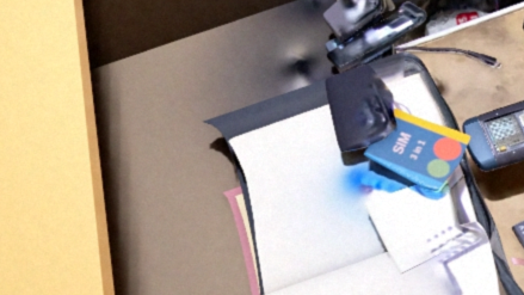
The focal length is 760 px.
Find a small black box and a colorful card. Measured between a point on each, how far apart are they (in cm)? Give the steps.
Small black box: at (356, 124), depth ≈ 62.4 cm
Colorful card: at (417, 157), depth ≈ 60.3 cm
Difference in the image plane ≈ 5.4 cm
Depth difference = 62.4 - 60.3 = 2.1 cm
Total distance = √(difference in the image plane² + depth difference²) = √(5.4² + 2.1²) = 5.8 cm
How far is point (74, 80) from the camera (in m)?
0.431
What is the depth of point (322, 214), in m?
0.604
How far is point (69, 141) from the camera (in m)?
0.406
